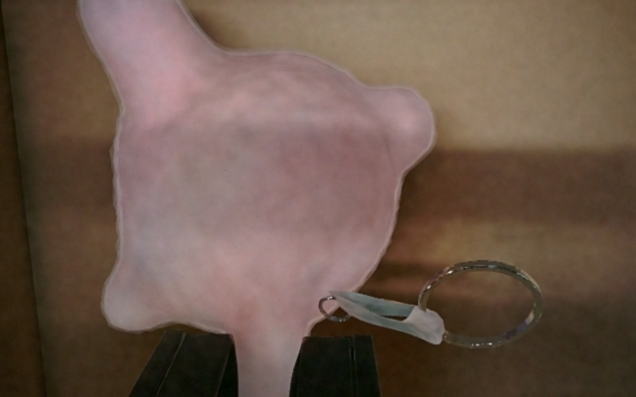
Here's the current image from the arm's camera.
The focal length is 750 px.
Query: need distance the surface at [42, 260] to the surface at [51, 237]
Answer in m. Leave out the unit.
Result: 0.009
Query: For this image, determine the depth of the surface at [540, 310]. Answer in m. Leave out the unit.
Result: 0.152
Query: Camera-to-surface at [524, 34] range, in m? Leave out the unit.
Result: 0.242
Query: What's the depth to the surface at [543, 233], in m? Leave out the unit.
Result: 0.257
Query: Determine whether the pink doll near [222, 197] or the surface at [42, 260] is closer to the camera.
Result: pink doll near [222, 197]
Query: Compute the depth of the surface at [90, 92] in camera coordinates. Answer in m. Leave out the unit.
Result: 0.248
Query: From this vantage point, how far off is the surface at [51, 237], in m? Leave out the unit.
Result: 0.260
